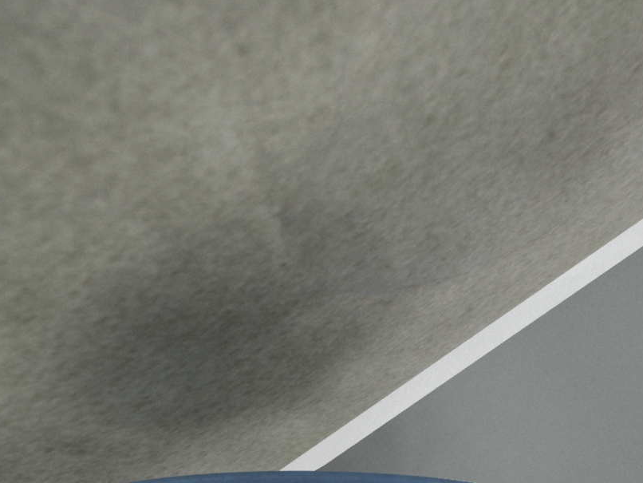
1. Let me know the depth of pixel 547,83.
around 24.7 centimetres
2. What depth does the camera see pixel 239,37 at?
around 15.6 centimetres
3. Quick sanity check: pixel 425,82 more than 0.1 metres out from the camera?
yes
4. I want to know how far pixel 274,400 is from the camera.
around 35.3 centimetres
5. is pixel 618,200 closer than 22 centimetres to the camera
no
